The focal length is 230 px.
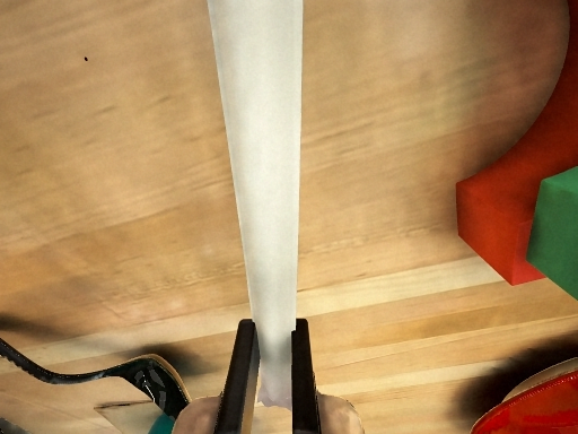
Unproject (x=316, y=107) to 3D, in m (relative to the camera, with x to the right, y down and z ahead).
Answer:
(0.011, -0.044, 0.094)

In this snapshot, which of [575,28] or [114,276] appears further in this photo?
[114,276]

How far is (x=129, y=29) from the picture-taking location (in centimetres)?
8.1

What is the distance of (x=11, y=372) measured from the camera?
0.667ft

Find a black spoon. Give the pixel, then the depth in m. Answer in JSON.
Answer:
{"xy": [152, 382], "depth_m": 0.197}

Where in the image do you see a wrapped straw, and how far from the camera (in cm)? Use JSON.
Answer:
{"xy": [268, 144], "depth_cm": 4.7}

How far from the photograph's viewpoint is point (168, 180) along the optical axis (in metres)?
0.11

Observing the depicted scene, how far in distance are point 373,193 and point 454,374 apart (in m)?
0.21

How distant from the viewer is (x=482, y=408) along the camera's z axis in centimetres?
25.4

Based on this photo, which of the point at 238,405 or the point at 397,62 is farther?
the point at 397,62

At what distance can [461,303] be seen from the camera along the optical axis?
160mm

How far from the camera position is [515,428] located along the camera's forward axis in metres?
0.26

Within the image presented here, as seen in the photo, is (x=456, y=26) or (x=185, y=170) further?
(x=185, y=170)

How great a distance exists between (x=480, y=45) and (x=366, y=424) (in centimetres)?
36.0

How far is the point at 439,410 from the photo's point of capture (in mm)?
256

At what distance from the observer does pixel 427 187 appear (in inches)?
4.47

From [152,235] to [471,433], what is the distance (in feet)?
1.08

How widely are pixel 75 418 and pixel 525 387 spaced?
1.487ft

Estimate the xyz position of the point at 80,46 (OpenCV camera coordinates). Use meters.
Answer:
(-0.074, -0.060, 0.083)
